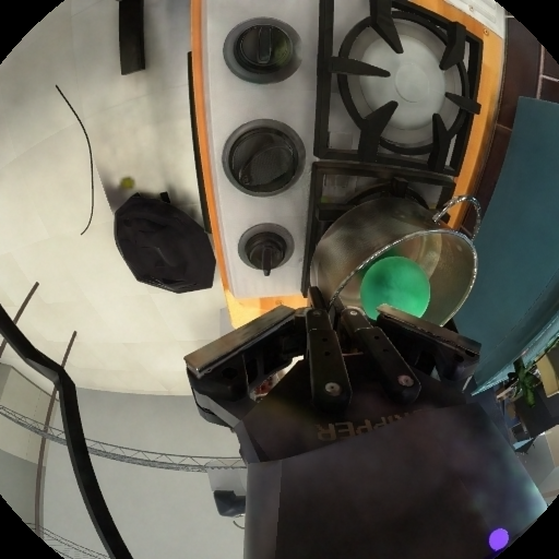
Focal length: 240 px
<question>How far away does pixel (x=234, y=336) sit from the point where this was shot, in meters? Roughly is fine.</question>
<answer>0.09 meters</answer>
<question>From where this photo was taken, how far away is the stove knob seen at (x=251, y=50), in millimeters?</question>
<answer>94 millimeters</answer>
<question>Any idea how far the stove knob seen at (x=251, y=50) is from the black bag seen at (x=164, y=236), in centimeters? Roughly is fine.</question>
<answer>69 centimeters</answer>
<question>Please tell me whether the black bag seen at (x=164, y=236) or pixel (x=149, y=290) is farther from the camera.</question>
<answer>Pixel (x=149, y=290)</answer>
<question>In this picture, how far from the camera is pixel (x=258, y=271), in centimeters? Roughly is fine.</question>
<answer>23 centimeters</answer>
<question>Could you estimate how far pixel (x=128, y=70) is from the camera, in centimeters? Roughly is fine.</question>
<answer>40 centimeters</answer>
